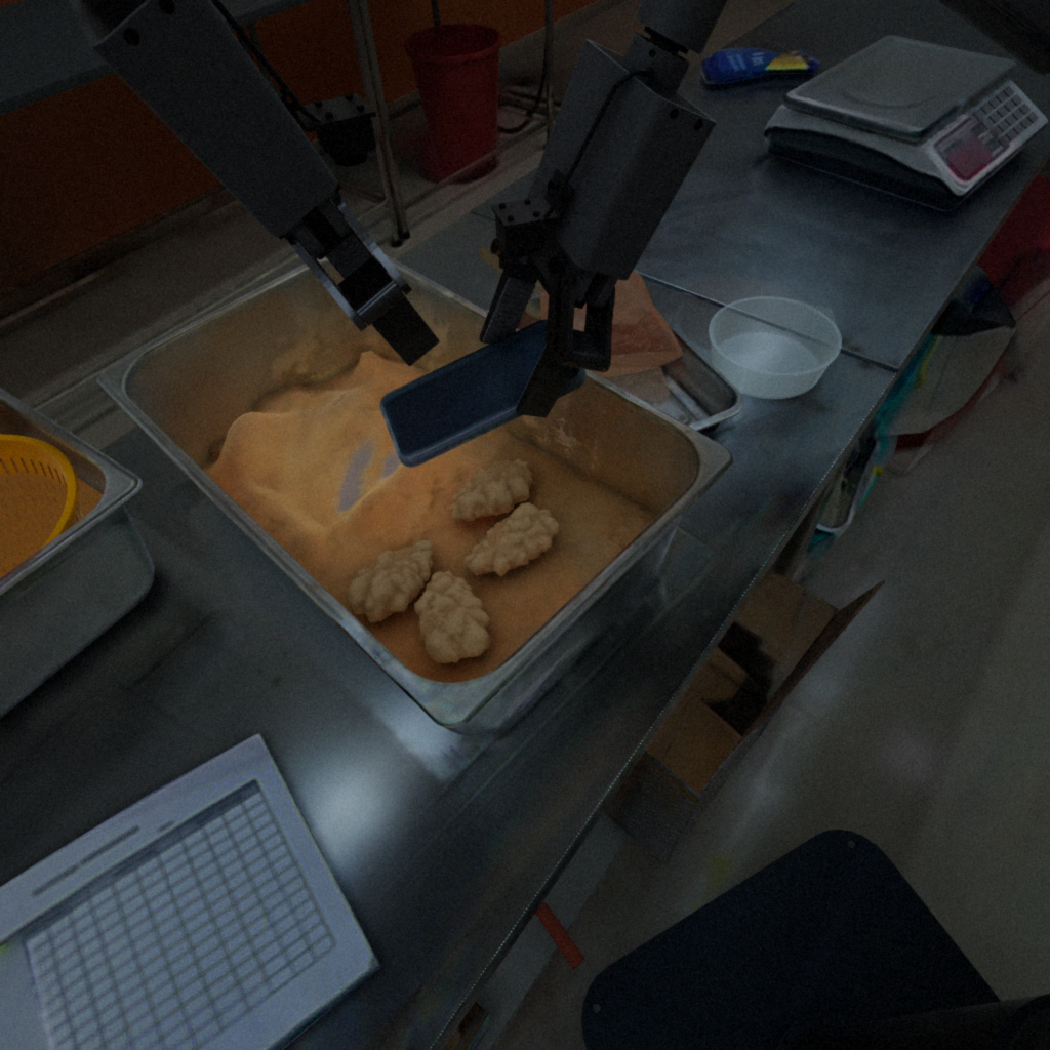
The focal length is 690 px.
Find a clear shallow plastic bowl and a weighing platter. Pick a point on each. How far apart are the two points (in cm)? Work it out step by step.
Clear shallow plastic bowl: pixel (778, 351), depth ≈ 86.9 cm
Weighing platter: pixel (904, 94), depth ≈ 108.4 cm
Offset across the image ≈ 53.4 cm
Depth offset = 108.4 − 86.9 = 21.5 cm
Straight-line distance = √(offset across the image² + depth offset²) = √(53.4² + 21.5²) = 57.6 cm
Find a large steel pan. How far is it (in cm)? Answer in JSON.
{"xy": [663, 456], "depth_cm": 61.4}
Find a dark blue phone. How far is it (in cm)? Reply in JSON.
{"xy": [423, 417], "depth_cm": 49.8}
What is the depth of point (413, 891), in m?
0.508
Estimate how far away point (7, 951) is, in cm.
48.4
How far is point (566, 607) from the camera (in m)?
0.482
